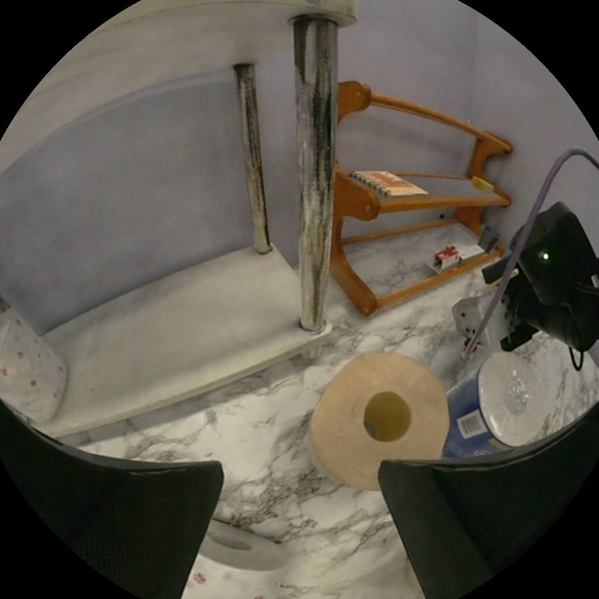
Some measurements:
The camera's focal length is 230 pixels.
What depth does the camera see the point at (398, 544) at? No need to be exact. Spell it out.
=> Thirteen centimetres
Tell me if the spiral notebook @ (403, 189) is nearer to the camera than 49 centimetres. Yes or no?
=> Yes
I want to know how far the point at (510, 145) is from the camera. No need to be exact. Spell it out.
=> Thirty centimetres
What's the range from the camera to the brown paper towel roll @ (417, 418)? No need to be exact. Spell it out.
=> Fifteen centimetres
